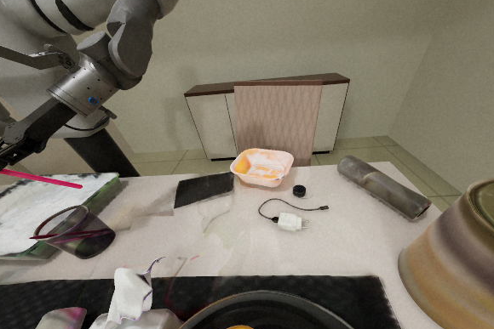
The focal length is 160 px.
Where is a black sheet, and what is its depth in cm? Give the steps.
Position in the image: (214, 185)
Edges: (175, 195), (234, 177)
Apparent size = √((234 - 175)² + (195 - 177)²) = 62 px
Real size ≈ 19.5 cm
Distance from the camera = focal length × real size / apparent size = 160 × 19.5 / 62 = 50.3 cm
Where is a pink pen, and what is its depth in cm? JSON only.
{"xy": [63, 183], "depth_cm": 32.7}
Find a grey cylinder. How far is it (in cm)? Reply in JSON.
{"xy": [374, 185], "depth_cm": 43.9}
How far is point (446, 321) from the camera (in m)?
0.245
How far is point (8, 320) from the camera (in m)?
0.305
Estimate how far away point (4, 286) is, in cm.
35.2
